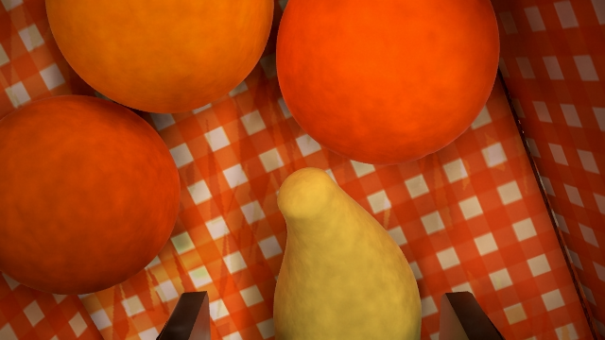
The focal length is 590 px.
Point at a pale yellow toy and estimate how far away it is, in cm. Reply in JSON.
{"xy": [326, 273], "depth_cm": 12.0}
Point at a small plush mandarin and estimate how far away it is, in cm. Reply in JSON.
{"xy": [99, 154], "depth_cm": 11.9}
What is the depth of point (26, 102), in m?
0.155
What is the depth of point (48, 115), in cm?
12.1
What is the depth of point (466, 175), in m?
0.152
